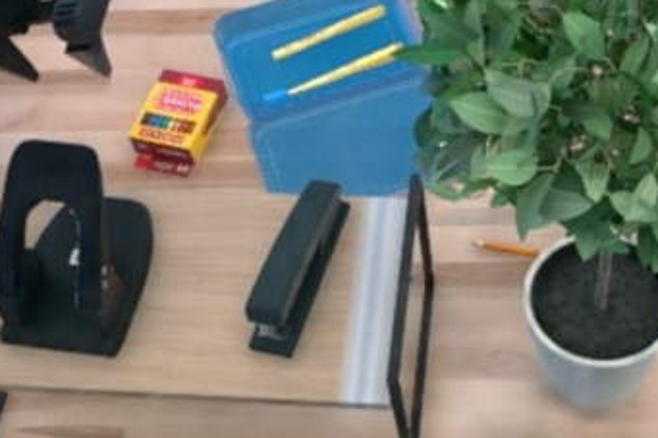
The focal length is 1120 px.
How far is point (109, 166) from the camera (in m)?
1.200
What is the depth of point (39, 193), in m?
0.877
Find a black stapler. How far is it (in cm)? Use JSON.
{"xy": [290, 290], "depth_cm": 88.0}
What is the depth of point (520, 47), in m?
0.708
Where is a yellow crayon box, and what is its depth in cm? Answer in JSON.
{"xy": [188, 99], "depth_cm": 120.1}
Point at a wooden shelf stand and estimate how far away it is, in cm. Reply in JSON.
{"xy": [180, 323], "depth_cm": 93.1}
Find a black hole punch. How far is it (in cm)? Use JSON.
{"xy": [89, 298], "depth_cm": 88.2}
